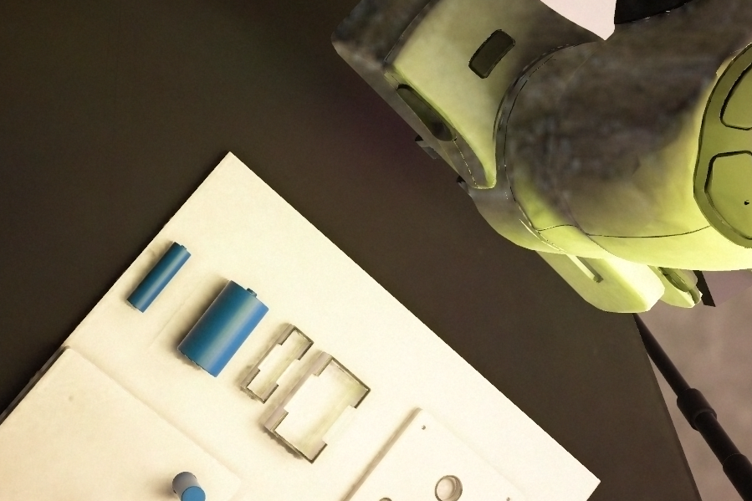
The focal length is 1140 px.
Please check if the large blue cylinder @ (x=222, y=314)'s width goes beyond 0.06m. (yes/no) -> no
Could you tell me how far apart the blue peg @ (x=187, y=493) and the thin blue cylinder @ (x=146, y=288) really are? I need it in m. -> 0.136
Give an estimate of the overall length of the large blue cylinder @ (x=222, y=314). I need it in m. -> 0.062
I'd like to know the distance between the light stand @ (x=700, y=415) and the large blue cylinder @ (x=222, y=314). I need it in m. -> 0.617
